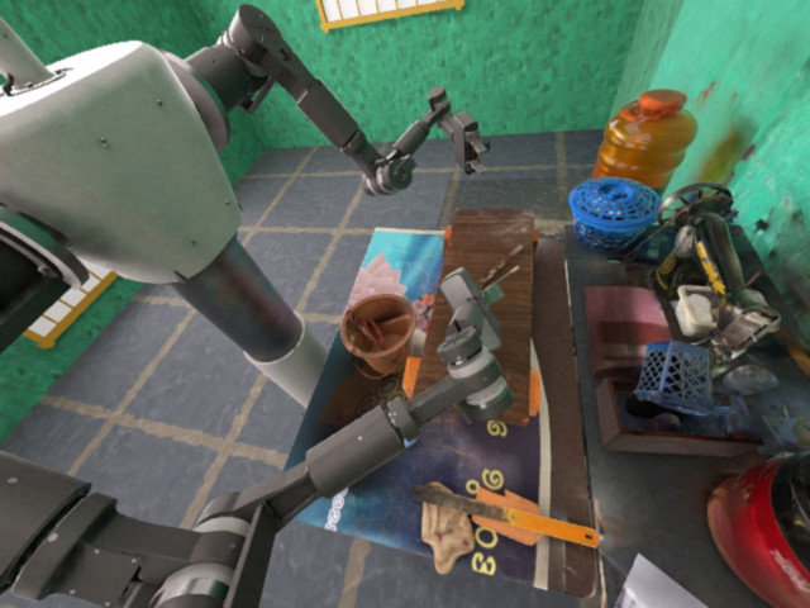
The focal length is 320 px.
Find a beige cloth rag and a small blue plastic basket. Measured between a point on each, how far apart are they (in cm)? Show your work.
Beige cloth rag: at (451, 542), depth ≈ 56.8 cm
Small blue plastic basket: at (673, 398), depth ≈ 53.9 cm
Offset in the image plane ≈ 45.2 cm
Depth offset = 56.8 − 53.9 = 2.9 cm
Total distance = √(offset in the image plane² + depth offset²) = √(45.2² + 2.9²) = 45.3 cm
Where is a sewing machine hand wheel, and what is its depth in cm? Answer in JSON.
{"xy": [685, 215], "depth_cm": 74.2}
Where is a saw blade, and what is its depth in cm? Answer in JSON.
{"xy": [510, 514], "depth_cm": 56.1}
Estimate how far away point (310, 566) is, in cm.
124.9
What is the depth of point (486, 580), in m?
1.135
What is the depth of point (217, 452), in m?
1.594
